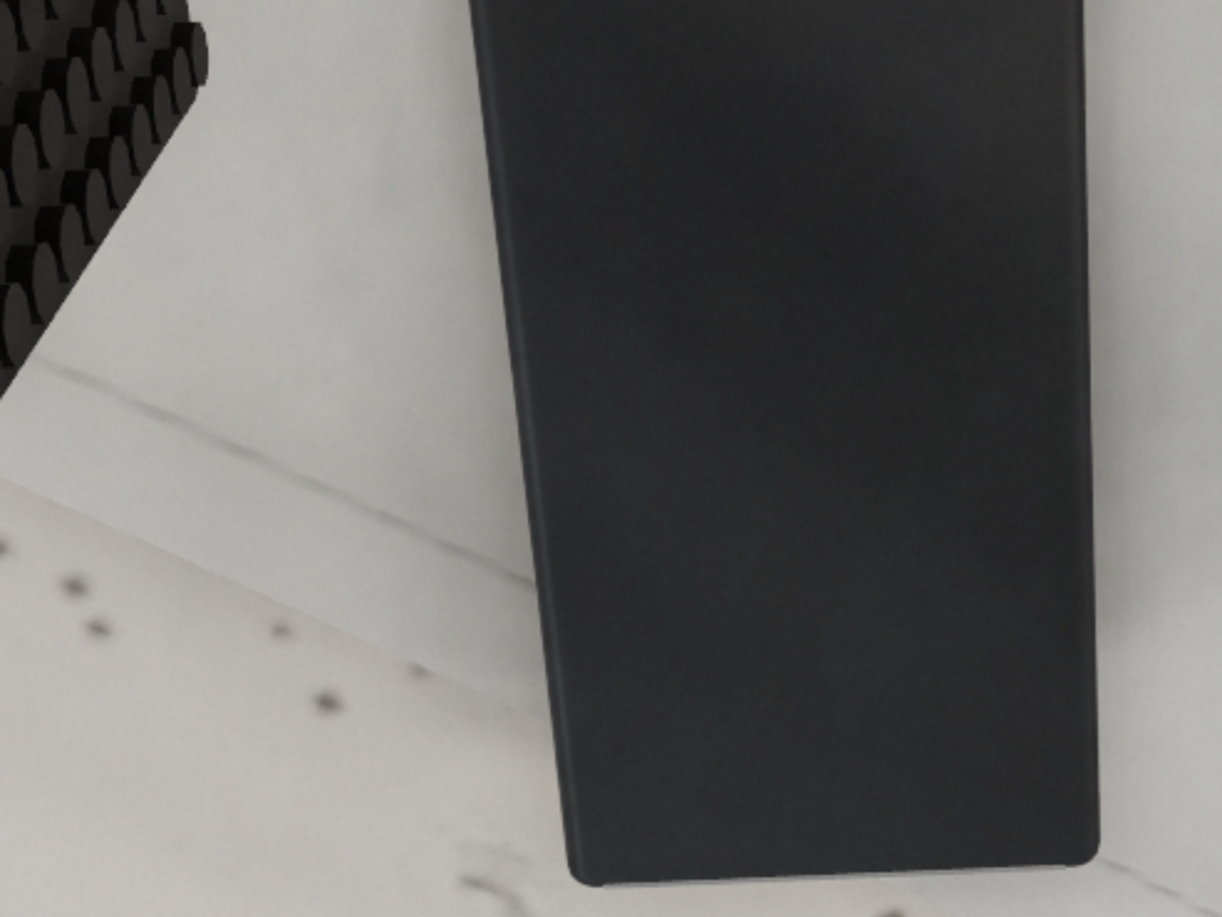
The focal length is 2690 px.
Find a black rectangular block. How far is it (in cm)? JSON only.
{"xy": [720, 496], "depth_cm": 16.4}
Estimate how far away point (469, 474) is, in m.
0.193
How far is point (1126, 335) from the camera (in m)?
0.188
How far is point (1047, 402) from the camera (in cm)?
16.1
